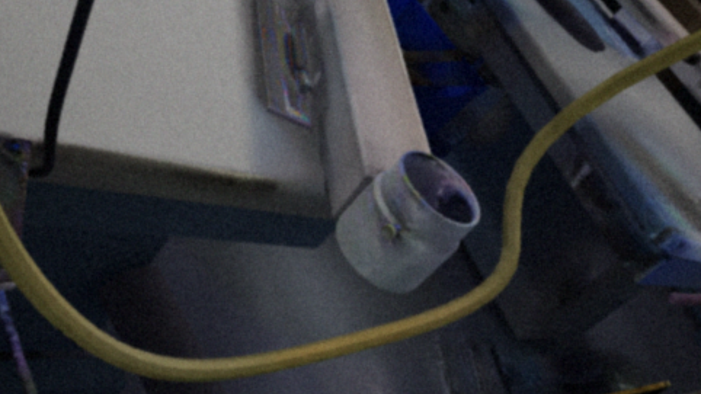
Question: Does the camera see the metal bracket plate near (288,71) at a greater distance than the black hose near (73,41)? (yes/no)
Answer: yes

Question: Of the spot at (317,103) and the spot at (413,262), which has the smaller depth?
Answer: the spot at (413,262)

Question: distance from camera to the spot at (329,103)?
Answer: 95 cm

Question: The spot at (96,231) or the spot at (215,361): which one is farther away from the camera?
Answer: the spot at (96,231)

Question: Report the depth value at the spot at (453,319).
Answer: 57 cm

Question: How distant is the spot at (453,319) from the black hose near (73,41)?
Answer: 32 cm

